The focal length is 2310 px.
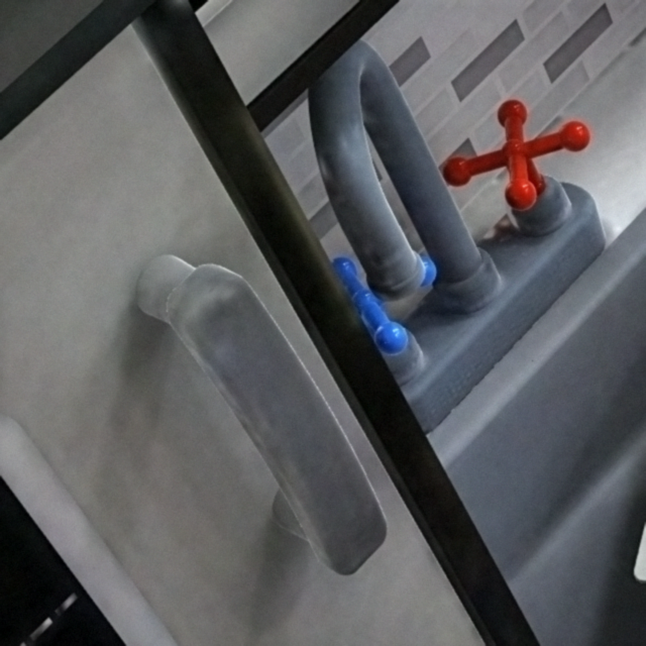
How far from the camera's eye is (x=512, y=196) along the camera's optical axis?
883mm

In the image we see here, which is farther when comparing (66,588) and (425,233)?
(425,233)

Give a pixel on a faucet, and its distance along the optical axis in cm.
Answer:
(355, 96), 78.7 cm

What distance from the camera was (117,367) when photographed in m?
0.530

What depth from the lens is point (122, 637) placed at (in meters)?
0.558

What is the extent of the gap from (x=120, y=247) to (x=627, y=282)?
0.434m

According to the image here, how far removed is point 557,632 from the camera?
2.941 ft

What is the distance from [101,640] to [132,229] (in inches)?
4.07

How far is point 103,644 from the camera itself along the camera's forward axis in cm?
55.5

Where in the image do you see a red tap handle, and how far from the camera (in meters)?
(521,174), 0.891 meters

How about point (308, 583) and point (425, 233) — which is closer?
point (308, 583)

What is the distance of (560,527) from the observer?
3.053 ft

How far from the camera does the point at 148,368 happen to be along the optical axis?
53.6cm

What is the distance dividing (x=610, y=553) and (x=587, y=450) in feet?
0.142

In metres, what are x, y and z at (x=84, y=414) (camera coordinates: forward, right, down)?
(0.528, -0.054, 0.021)

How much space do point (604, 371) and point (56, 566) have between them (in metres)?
0.426

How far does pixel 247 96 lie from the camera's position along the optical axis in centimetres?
72.8

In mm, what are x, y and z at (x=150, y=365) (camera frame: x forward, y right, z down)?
(537, -40, 10)

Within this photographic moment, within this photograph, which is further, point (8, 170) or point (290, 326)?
point (290, 326)
